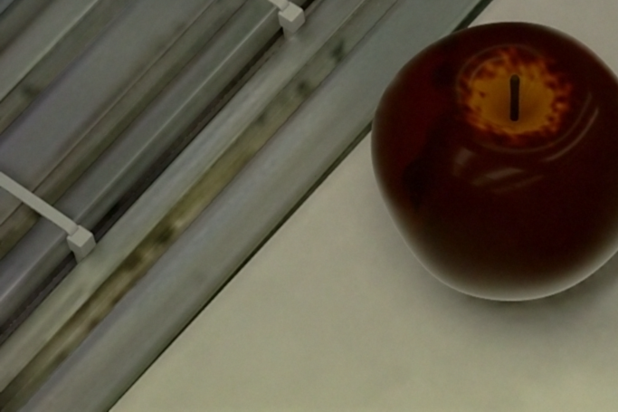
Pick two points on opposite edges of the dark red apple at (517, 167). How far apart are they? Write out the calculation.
True span ≈ 7.9 cm
Endpoints: (433, 42), (589, 275)
Span in pixels = sqrt((589 - 433)^2 + (275 - 42)^2) = 280 px
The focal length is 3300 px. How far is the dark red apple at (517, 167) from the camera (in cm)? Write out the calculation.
Depth = focal length * true span / span in pixels = 3300 * 7.9 / 280 = 93.1 cm
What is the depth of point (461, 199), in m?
0.91
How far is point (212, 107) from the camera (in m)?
1.05
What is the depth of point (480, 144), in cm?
90.5
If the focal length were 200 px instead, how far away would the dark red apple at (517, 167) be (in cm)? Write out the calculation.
Depth = focal length * true span / span in pixels = 200 * 7.9 / 280 = 5.6 cm
